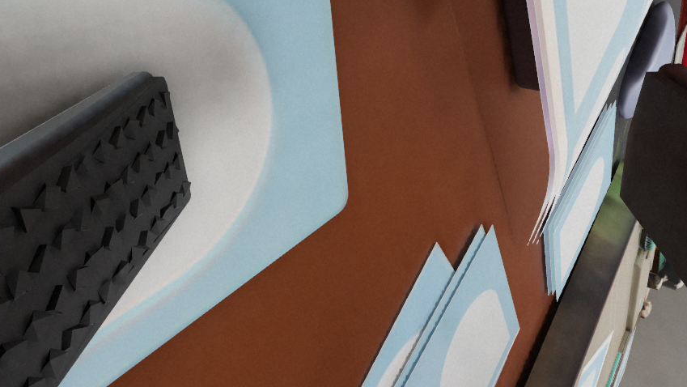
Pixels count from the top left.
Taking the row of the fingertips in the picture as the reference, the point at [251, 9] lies above it.
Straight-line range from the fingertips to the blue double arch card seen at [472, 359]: 24.6 cm.
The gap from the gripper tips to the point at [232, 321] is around 8.1 cm.
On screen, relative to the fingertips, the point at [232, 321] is lower.
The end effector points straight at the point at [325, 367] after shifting 2.5 cm to the left and 11.1 cm down.
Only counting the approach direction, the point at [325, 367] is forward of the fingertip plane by 4.4 cm.
